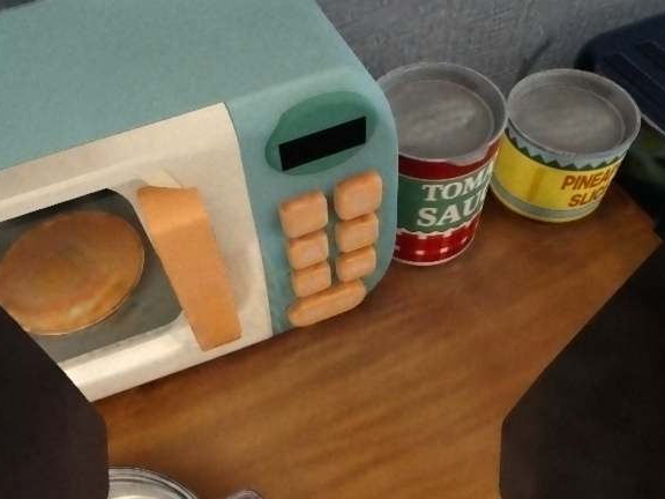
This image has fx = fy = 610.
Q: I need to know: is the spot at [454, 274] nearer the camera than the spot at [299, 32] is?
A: Nope.
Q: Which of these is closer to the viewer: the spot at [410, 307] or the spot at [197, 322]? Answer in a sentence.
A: Of the spot at [410, 307] and the spot at [197, 322], the one in front from the camera's view is the spot at [197, 322].
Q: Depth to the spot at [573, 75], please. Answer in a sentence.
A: From the lens, the spot at [573, 75] is about 338 millimetres away.
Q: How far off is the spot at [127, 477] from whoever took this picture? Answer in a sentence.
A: The distance from the camera to the spot at [127, 477] comes out to 241 millimetres.
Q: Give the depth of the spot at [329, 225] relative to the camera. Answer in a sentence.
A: From where the picture was taken, the spot at [329, 225] is about 245 millimetres away.
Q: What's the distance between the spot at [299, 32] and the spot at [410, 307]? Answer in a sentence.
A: The estimated distance from the spot at [410, 307] to the spot at [299, 32] is 159 millimetres.
